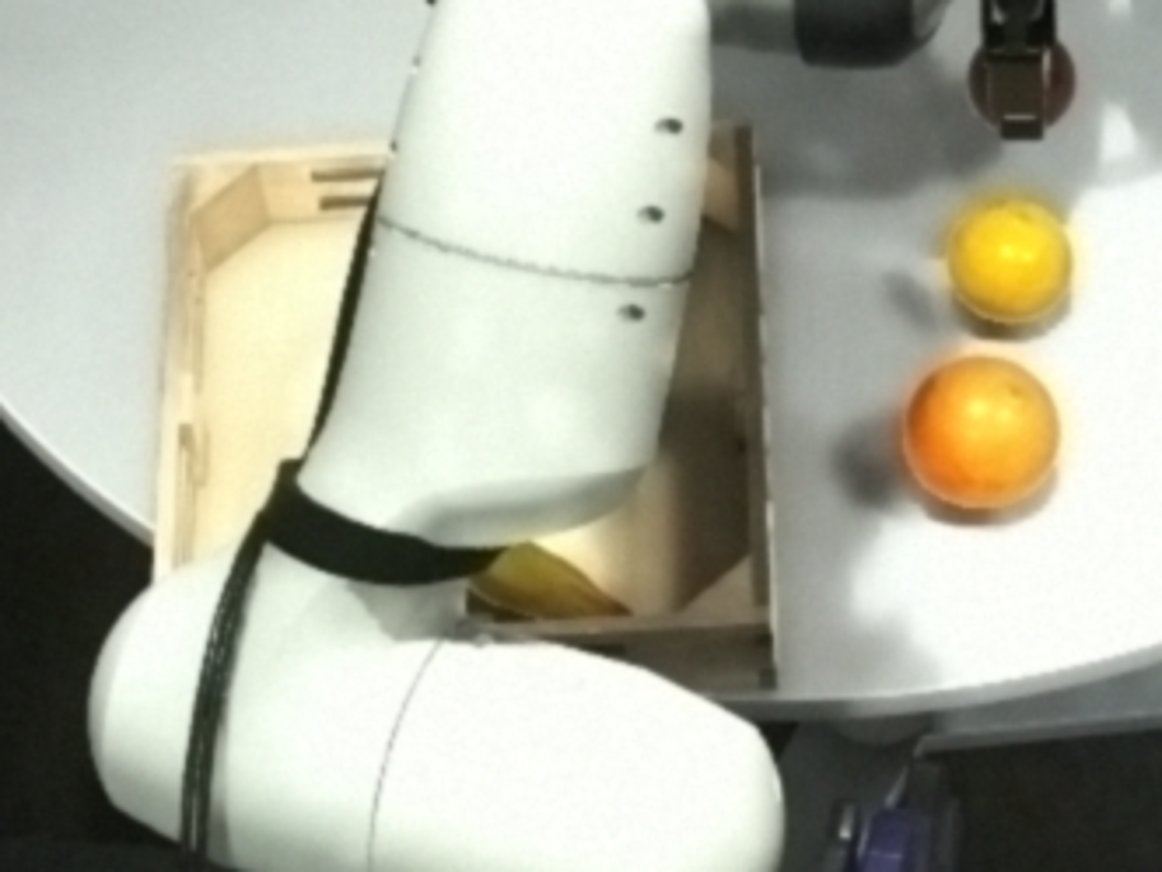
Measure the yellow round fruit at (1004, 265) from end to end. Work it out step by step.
Physical size: about 5.8 cm
Opposite edges: (966, 304), (1053, 217)
Size in pixels = sqrt((1053 - 966)^2 + (304 - 217)^2) = 123 px
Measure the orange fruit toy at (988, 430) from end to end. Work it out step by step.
Physical size: about 7.2 cm
Opposite edges: (903, 430), (1059, 430)
Size in pixels = 1059 - 903 = 156 px
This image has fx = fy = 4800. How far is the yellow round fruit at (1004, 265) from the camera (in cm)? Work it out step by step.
Distance = focal length * physical size / size in pixels = 4800 * 5.8 / 123 = 226.3 cm
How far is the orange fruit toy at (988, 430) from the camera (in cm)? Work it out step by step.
Distance = focal length * physical size / size in pixels = 4800 * 7.2 / 156 = 221.5 cm
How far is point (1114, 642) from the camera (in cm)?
221.0
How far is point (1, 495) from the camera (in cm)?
322.1
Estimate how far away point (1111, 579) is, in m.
2.23
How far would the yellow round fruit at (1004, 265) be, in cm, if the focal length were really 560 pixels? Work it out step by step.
Distance = focal length * physical size / size in pixels = 560 * 5.8 / 123 = 26.4 cm
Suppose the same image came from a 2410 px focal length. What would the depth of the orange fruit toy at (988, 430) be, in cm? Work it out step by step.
Distance = focal length * physical size / size in pixels = 2410 * 7.2 / 156 = 111.2 cm
